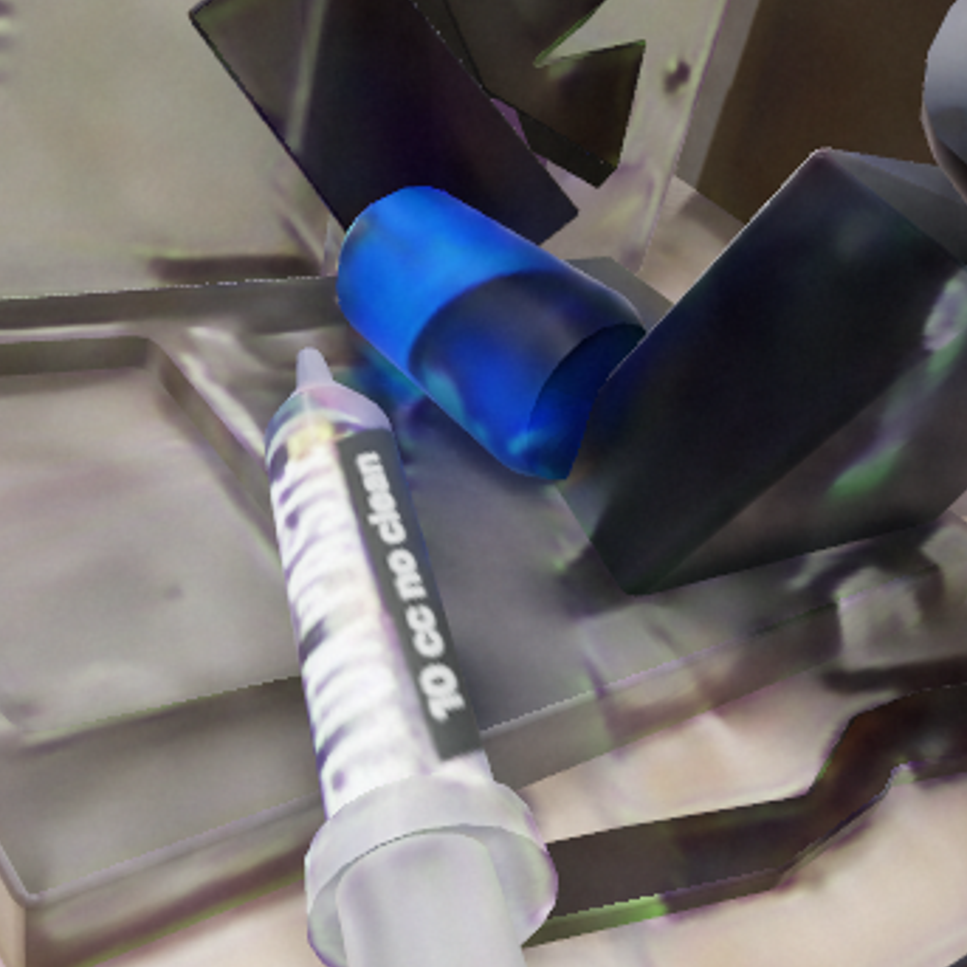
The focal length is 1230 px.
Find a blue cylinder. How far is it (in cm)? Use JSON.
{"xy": [401, 260], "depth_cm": 17.4}
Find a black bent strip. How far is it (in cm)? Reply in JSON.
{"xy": [779, 850], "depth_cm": 14.8}
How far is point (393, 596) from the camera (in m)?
0.132
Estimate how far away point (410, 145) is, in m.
0.193
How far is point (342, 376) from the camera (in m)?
0.185
